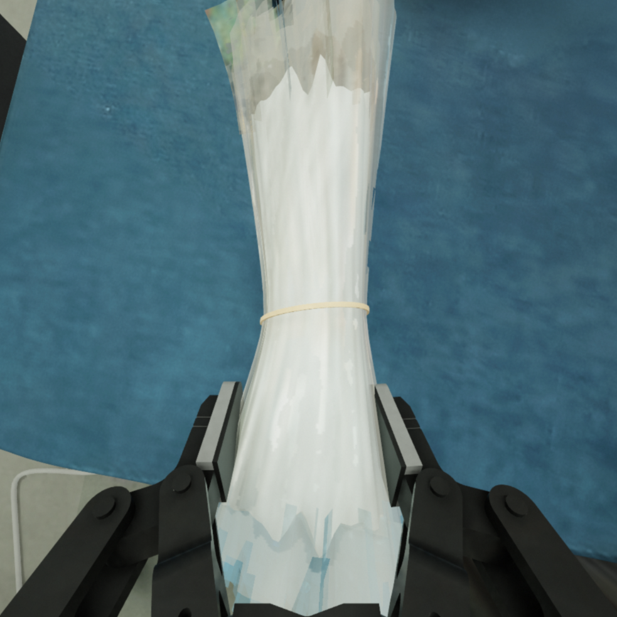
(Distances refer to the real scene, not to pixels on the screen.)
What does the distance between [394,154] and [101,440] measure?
32.2cm

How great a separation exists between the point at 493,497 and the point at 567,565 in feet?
0.056

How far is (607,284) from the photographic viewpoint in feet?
0.796

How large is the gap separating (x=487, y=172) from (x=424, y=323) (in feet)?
0.440

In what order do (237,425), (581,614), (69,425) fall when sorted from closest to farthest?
(581,614)
(237,425)
(69,425)

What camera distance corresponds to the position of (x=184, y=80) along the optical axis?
0.800 feet

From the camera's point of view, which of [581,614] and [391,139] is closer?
[581,614]

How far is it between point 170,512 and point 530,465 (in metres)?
0.267

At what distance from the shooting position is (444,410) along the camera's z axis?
235 millimetres

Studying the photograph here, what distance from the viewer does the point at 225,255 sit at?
23.7cm

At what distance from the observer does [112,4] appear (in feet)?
0.806

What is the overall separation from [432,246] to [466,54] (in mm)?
167

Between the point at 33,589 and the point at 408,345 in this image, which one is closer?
the point at 33,589

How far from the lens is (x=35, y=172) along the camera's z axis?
9.35 inches

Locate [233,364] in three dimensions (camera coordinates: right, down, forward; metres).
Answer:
(-0.059, 0.043, 0.233)

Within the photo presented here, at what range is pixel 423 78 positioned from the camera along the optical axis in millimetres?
248

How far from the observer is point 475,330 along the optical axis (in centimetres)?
23.9

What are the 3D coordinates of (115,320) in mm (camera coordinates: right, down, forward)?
(-151, 9, 233)

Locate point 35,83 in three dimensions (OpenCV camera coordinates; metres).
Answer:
(-0.225, -0.186, 0.241)

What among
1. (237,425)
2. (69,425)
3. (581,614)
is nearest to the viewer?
(581,614)

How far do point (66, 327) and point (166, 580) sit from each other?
0.775 ft

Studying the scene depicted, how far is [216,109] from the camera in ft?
0.797

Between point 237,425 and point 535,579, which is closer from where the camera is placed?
point 535,579
